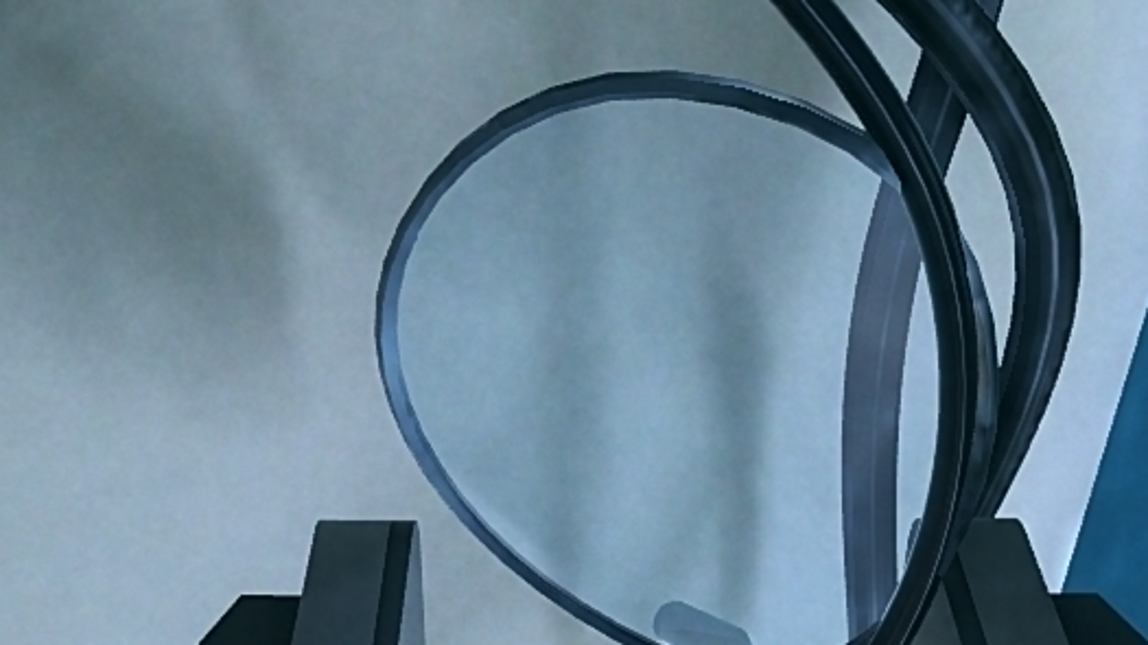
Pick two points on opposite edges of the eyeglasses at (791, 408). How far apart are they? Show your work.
Real size ≈ 4.3 cm
Opposite edges: (391, 408), (1047, 408)
Apparent size = 1047 − 391 = 656 px
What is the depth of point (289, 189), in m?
0.13
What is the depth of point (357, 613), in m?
0.11
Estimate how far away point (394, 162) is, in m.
0.13
